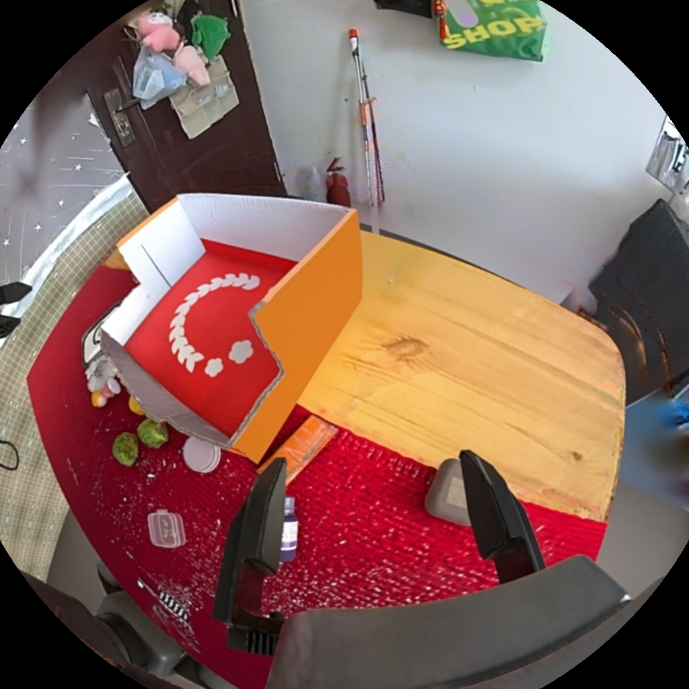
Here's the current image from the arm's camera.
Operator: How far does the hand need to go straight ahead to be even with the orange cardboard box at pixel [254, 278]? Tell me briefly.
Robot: About 265 millimeters, forward only.
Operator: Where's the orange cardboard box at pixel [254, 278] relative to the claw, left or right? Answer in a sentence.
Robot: For the orange cardboard box at pixel [254, 278], it's left.
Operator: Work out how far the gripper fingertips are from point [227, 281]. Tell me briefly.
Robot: approx 322 millimeters
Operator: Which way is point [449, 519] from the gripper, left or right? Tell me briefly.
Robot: Right!
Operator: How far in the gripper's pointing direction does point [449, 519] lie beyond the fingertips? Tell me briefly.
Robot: Roughly 6 millimeters ahead of the tips.
